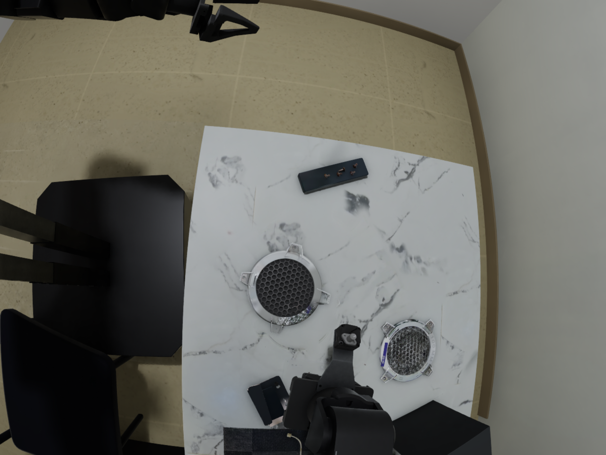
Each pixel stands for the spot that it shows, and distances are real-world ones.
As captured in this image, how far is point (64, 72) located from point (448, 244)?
6.257 feet

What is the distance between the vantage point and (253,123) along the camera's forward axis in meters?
1.360

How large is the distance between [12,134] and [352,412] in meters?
1.900

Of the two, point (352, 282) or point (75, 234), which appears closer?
point (352, 282)

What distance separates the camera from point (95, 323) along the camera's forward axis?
0.852m

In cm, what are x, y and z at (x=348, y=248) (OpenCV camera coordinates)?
(7.3, 3.4, 50.5)

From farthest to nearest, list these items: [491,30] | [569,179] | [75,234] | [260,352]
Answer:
[491,30] > [569,179] > [75,234] > [260,352]

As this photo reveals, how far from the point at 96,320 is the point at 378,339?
0.896m

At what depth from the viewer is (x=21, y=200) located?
1.067 metres

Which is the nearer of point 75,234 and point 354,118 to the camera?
point 75,234

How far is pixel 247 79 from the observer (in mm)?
1400

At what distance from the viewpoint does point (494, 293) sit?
1392 millimetres

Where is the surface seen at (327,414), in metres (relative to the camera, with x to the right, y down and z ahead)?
(0.023, 0.177, 0.260)

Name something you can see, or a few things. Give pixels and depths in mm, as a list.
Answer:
- silver grille [294,280]: 469 mm

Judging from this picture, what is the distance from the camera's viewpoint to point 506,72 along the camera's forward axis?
1321 millimetres

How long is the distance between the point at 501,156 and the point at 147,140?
1.761m

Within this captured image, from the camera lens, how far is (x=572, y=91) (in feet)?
3.017

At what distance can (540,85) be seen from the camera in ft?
3.603
